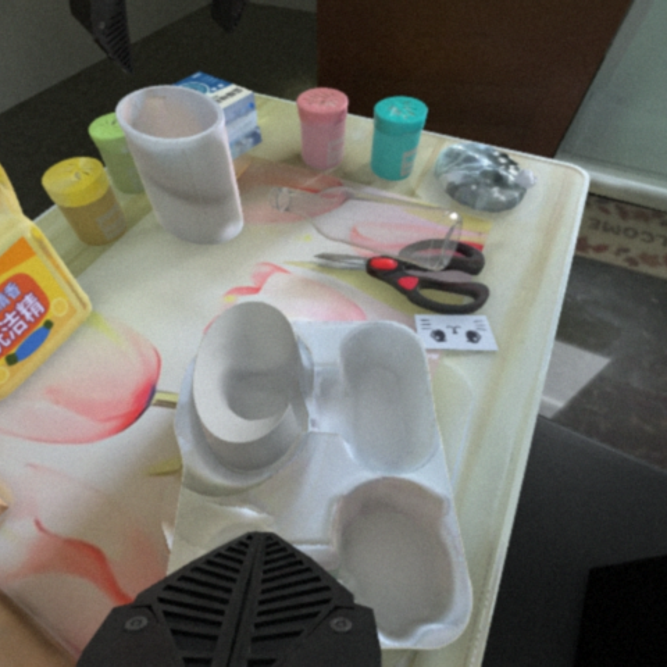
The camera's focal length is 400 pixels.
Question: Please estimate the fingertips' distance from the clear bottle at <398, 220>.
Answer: About 33.5 cm straight-line.

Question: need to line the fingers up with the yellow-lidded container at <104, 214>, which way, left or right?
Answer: Confirmed: left.

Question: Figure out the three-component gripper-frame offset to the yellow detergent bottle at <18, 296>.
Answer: Looks like 22.0 cm to the left, 12.7 cm up and 19.1 cm forward.

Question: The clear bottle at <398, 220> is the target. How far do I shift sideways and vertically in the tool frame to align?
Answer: The in-plane displacement from the gripper axis to the clear bottle at <398, 220> amounts to 10.5 cm to the right and 21.0 cm up.

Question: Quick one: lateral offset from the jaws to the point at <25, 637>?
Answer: Roughly 14.9 cm to the left.

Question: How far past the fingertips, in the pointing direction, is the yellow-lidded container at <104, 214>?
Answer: Something like 29.8 cm.

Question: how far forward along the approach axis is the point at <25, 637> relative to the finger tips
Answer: It's 11.5 cm.

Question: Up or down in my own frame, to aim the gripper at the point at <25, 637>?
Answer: In gripper coordinates, the vertical direction toward the point at <25, 637> is down.

